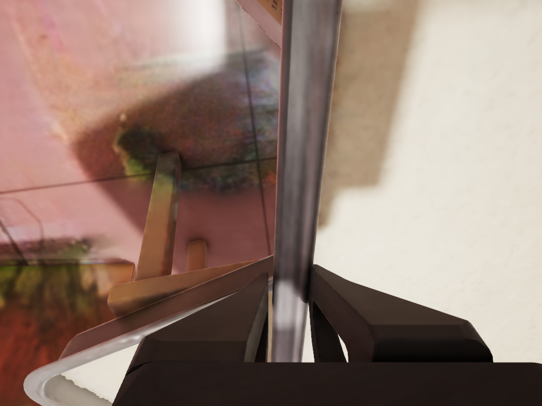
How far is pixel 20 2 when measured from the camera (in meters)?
0.45

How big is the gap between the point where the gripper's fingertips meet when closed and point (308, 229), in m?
0.03

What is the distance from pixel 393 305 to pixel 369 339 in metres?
0.02

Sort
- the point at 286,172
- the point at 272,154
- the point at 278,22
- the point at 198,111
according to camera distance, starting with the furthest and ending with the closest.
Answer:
1. the point at 272,154
2. the point at 198,111
3. the point at 278,22
4. the point at 286,172

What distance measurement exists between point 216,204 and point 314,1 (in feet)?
1.85

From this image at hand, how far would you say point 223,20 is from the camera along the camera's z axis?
0.48 meters

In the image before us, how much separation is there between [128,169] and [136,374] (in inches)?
21.89

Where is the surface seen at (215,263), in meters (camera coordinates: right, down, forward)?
(-0.097, 0.106, 0.715)

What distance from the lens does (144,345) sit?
7.0 cm

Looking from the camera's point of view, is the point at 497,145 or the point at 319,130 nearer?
the point at 319,130

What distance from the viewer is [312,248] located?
130mm

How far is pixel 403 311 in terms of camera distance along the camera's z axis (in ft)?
0.26

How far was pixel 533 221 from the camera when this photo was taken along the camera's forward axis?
0.549 feet

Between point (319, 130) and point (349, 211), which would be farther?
point (349, 211)

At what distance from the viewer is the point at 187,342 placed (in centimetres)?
6.9

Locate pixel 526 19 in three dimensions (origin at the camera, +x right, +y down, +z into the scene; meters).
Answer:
(0.074, -0.053, 0.118)

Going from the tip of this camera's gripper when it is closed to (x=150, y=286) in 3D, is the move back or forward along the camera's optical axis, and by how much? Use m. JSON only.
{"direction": "forward", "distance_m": 0.212}

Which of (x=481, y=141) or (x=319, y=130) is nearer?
(x=319, y=130)

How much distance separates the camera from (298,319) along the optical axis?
0.491 ft

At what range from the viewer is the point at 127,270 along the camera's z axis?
0.67m

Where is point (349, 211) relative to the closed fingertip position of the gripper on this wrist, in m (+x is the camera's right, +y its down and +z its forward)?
(0.023, -0.026, 0.006)

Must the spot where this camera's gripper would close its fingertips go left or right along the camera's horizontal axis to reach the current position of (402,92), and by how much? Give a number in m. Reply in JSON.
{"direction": "right", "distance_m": 0.034}

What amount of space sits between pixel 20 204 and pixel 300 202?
23.97 inches

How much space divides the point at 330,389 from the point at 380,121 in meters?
0.09

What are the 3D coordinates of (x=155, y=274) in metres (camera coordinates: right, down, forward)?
(-0.109, 0.068, 0.384)

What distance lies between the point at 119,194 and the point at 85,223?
0.263 feet

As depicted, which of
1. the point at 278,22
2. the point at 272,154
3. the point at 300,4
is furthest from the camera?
the point at 272,154
